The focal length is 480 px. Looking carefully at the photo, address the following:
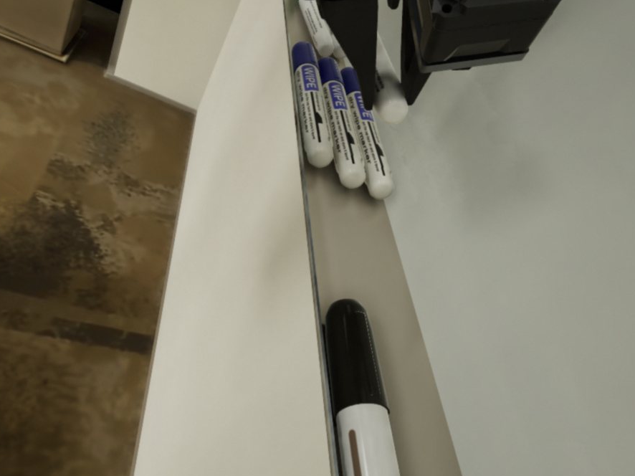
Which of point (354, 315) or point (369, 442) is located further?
point (354, 315)

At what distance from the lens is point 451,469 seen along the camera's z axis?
0.595 feet

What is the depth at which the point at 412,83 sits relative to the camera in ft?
0.719

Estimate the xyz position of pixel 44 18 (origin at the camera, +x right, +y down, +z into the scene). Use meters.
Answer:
(-0.847, -0.682, 1.451)

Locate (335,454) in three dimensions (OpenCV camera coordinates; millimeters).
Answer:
(5, 65, 147)

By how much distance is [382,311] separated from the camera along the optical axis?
22.1cm

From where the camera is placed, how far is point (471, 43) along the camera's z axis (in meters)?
0.106

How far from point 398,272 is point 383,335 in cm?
4.6

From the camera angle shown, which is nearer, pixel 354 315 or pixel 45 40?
pixel 354 315

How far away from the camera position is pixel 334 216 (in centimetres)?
25.3

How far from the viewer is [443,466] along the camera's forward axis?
0.180 metres

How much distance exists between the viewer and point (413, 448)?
0.587 ft

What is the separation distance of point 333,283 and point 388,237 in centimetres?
6.0

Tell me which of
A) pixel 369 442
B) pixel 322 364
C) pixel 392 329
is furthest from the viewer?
pixel 392 329

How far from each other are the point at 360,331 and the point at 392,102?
4.37 inches

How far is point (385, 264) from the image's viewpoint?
0.808 feet

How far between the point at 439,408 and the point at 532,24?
149mm

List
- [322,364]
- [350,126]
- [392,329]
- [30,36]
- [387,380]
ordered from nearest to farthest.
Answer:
[322,364] → [387,380] → [392,329] → [350,126] → [30,36]

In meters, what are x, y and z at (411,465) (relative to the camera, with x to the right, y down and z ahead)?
(0.033, 0.080, 0.174)

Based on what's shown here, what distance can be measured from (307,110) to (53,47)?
1.586 m

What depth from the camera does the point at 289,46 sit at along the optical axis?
0.349 meters

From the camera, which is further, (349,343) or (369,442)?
(349,343)

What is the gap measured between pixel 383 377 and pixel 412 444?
0.027 m
